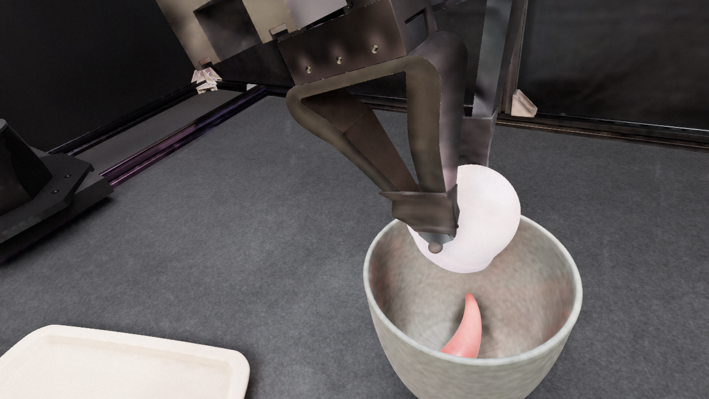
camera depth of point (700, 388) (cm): 21.8
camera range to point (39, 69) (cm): 55.8
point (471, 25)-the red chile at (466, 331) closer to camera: red chile at (466, 331)
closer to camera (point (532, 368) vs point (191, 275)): point (532, 368)
